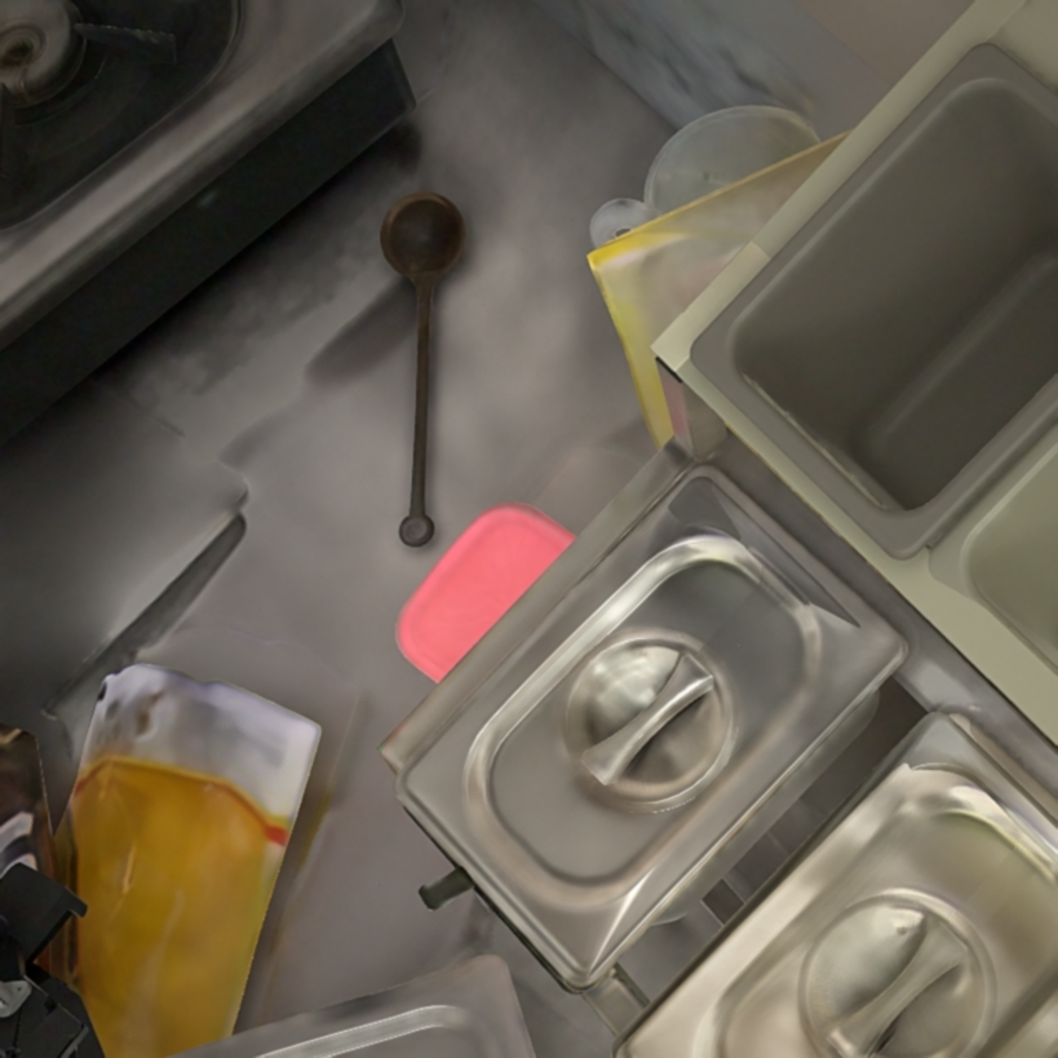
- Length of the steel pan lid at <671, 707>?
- 17.6 cm
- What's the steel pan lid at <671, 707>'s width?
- 11.2 cm
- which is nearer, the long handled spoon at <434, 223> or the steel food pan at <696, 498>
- the steel food pan
